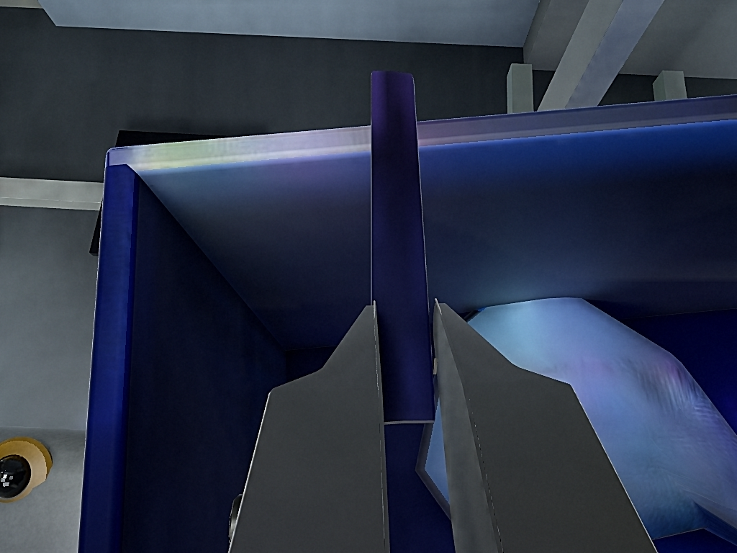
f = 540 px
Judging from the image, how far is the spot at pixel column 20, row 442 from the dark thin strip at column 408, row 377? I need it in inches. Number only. 24.6
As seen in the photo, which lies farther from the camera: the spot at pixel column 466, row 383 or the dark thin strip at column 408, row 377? dark thin strip at column 408, row 377
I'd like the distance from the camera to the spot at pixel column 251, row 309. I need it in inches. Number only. 15.2
